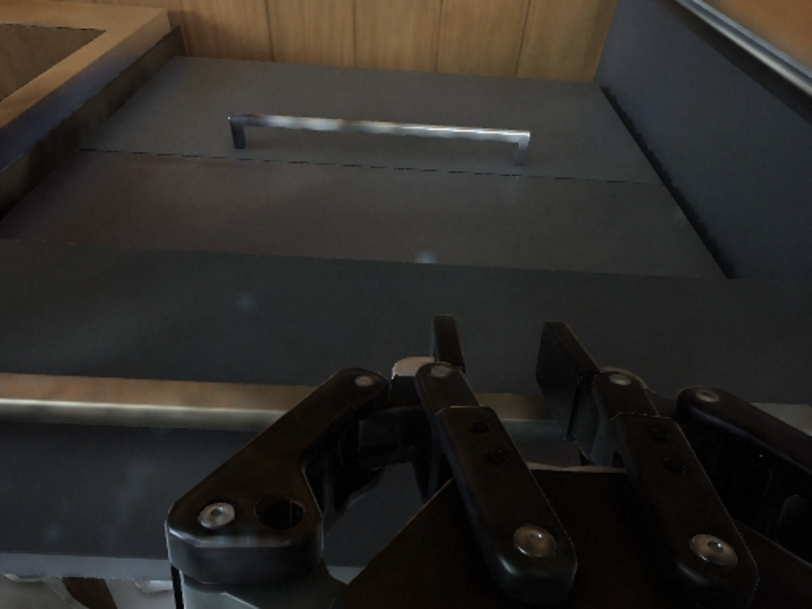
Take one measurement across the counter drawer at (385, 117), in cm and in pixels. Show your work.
Physical size ≈ 65.6 cm
Opposite edges: (126, 102), (629, 133)
Apparent size = √((629 − 126)² + (133 − 102)²) = 504 px
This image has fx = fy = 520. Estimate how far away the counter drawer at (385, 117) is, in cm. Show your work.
Distance = focal length × physical size ÷ apparent size = 520 × 65.6 ÷ 504 = 67.7 cm
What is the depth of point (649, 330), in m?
0.242
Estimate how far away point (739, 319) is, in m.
0.250
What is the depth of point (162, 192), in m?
0.520
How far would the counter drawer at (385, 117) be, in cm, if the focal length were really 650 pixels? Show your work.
Distance = focal length × physical size ÷ apparent size = 650 × 65.6 ÷ 504 = 84.6 cm
